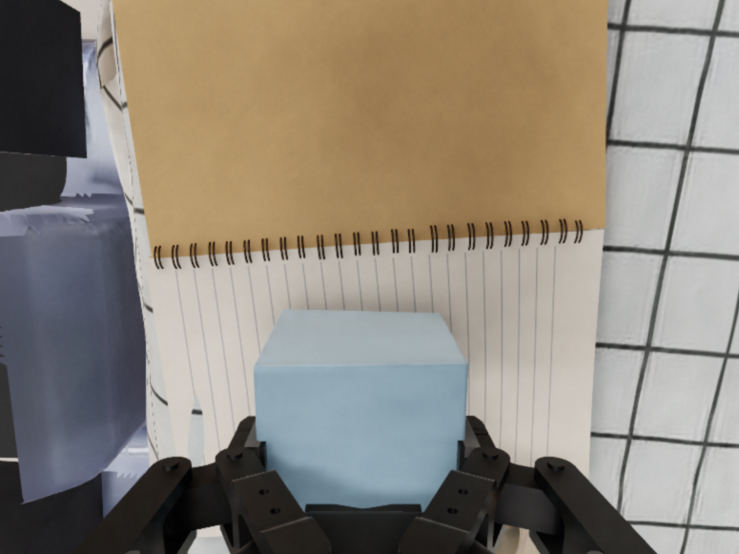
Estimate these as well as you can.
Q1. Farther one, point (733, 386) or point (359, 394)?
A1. Probably point (733, 386).

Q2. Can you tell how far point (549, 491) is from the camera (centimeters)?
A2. Roughly 15 cm from the viewpoint.

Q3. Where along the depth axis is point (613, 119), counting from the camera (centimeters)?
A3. 24 cm from the camera.

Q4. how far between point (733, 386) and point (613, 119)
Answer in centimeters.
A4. About 15 cm apart.

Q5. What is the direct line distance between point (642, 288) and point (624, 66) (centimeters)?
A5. 10 cm

